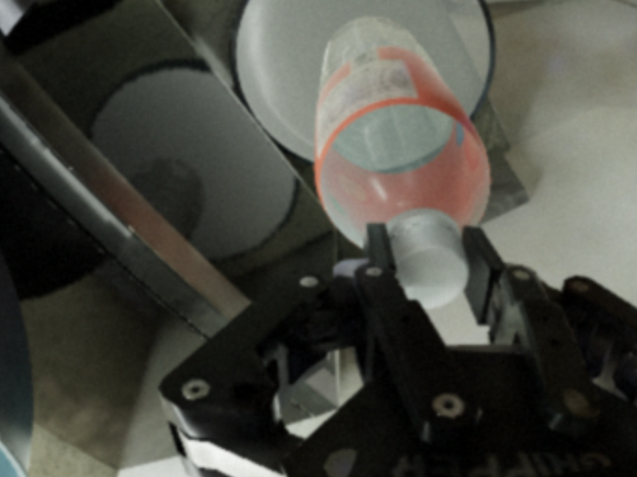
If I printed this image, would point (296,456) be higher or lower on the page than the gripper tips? lower
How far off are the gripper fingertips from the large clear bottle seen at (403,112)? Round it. about 6 centimetres
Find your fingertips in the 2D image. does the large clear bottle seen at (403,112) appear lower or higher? higher
